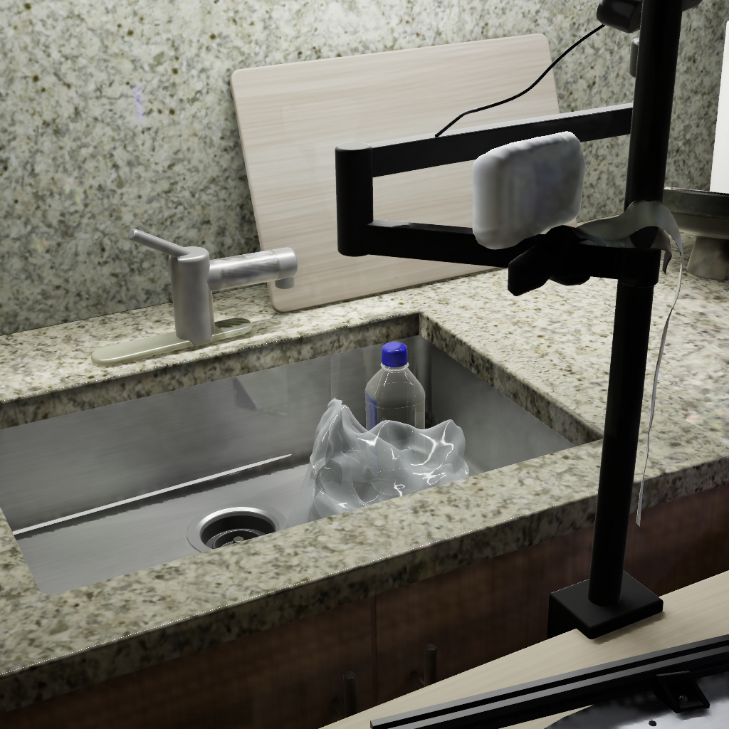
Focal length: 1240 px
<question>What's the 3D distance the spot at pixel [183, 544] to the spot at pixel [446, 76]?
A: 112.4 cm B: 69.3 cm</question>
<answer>B</answer>
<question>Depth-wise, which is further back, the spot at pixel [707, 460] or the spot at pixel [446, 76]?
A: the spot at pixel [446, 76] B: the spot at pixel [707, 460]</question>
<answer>A</answer>
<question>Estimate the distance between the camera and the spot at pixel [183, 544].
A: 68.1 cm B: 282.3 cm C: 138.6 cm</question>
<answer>C</answer>
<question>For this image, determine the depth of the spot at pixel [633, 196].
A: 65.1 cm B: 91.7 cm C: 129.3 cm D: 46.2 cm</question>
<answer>B</answer>
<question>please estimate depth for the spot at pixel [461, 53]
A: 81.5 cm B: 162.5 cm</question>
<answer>B</answer>
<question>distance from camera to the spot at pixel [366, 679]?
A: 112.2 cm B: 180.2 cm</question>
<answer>A</answer>
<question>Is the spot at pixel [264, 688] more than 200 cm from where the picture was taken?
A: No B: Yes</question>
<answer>A</answer>
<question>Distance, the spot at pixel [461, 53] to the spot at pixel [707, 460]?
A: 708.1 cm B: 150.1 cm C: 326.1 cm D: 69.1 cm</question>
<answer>D</answer>
